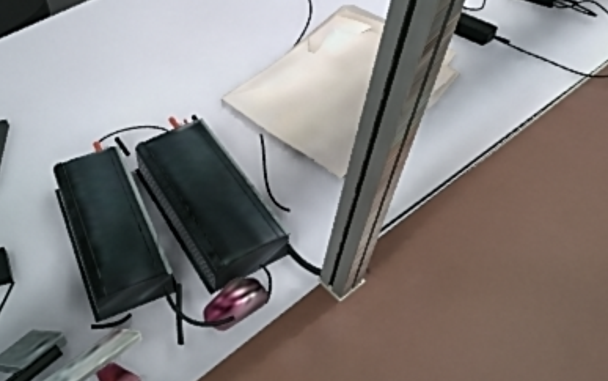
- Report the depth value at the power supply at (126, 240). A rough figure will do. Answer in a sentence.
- It's roughly 0.76 metres from the lens.
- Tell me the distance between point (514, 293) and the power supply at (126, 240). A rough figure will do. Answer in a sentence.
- It comes to 0.51 metres.
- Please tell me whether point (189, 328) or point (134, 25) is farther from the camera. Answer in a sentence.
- It would be point (134, 25).
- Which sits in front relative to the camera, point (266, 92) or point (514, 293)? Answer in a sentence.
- It looks like point (514, 293) is nearer.
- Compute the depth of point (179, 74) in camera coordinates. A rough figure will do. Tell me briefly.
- Maybe 1.04 metres.
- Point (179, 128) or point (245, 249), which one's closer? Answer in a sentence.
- That's point (245, 249).
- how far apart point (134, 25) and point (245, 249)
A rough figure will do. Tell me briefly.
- roughly 0.58 metres
